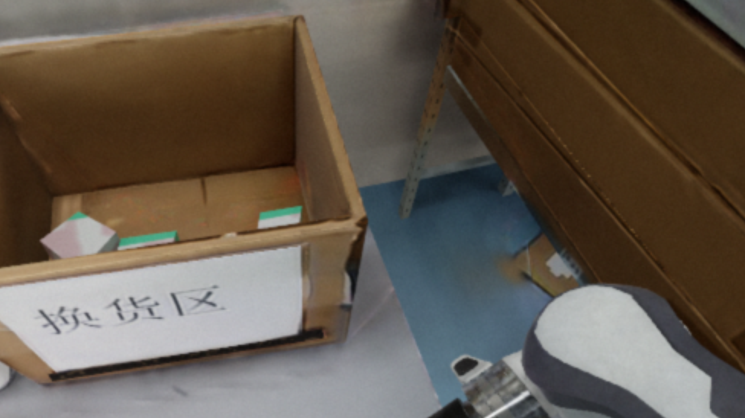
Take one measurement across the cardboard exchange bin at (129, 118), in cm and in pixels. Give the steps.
True span ≈ 41.8 cm
Edge pixels: (105, 35), (141, 370)
Apparent span = √((141 − 105)² + (370 − 35)²) = 337 px
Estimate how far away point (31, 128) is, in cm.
73.6
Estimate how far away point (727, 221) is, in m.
0.682
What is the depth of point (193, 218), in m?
0.826
